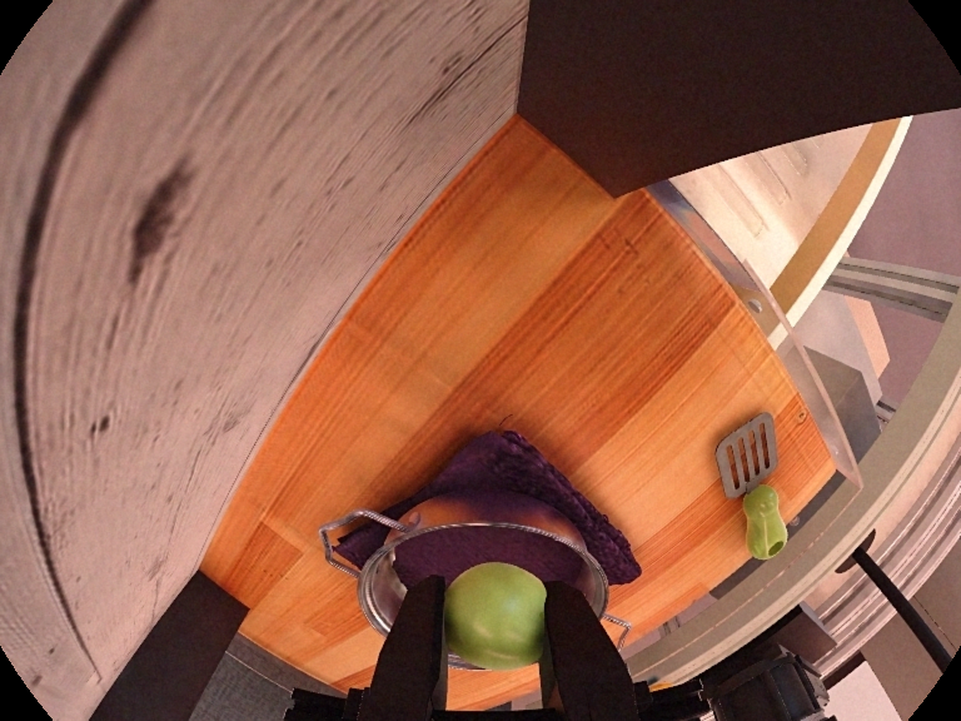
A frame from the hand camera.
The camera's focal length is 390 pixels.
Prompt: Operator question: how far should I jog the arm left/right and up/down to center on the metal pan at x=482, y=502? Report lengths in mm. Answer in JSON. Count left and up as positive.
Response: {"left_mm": 4, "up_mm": 13}

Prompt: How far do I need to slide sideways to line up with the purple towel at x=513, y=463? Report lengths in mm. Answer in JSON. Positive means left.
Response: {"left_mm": -8}

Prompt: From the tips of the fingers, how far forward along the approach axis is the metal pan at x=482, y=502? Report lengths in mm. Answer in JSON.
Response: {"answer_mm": 35}

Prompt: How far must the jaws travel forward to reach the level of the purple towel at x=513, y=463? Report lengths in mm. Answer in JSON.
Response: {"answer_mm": 44}

